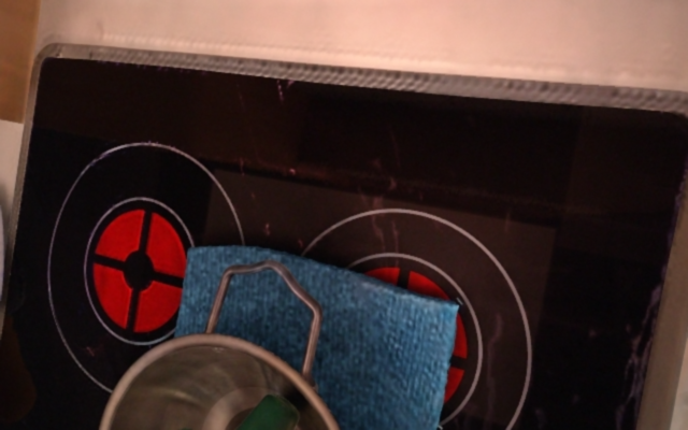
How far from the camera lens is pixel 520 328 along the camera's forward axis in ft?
0.560

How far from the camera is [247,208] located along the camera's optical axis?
0.692 ft

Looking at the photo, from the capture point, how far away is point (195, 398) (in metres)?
0.200

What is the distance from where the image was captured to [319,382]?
188 millimetres

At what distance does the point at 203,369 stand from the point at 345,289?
5.8 centimetres

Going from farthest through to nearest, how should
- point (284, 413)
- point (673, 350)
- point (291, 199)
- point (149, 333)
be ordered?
1. point (149, 333)
2. point (291, 199)
3. point (284, 413)
4. point (673, 350)

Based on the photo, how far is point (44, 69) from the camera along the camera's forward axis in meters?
0.257

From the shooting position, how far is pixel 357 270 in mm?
193

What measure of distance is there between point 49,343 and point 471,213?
0.650 ft

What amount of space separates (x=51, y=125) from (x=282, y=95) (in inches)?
4.78

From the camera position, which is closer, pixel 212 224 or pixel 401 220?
pixel 401 220

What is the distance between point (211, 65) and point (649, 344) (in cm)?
18.1

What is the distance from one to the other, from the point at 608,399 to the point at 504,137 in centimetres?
8.4

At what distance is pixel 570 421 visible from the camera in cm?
16.5

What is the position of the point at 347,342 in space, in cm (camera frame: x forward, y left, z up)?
(18.4, -0.1, -4.2)

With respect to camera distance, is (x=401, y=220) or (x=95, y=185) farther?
(x=95, y=185)

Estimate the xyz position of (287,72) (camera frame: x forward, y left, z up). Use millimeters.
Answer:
(205, 21, 53)

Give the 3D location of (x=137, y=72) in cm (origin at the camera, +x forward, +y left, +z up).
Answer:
(23.5, 8.8, 6.0)

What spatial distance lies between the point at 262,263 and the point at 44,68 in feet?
0.555

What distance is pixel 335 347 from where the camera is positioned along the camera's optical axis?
0.186m

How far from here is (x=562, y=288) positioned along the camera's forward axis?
0.546 feet

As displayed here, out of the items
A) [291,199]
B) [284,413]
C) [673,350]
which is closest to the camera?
[673,350]

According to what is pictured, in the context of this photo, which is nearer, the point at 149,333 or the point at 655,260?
the point at 655,260
